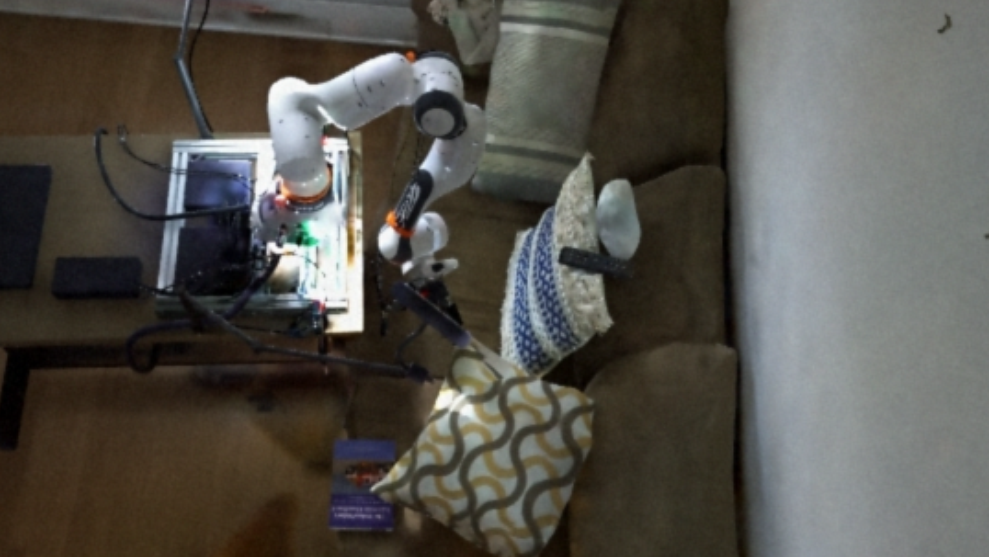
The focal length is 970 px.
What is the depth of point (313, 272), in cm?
239.5
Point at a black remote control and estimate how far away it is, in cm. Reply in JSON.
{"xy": [578, 261], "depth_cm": 233.9}
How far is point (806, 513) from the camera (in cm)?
186.3
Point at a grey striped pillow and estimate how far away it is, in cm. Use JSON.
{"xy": [522, 140], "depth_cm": 278.5}
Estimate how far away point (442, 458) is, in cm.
229.5
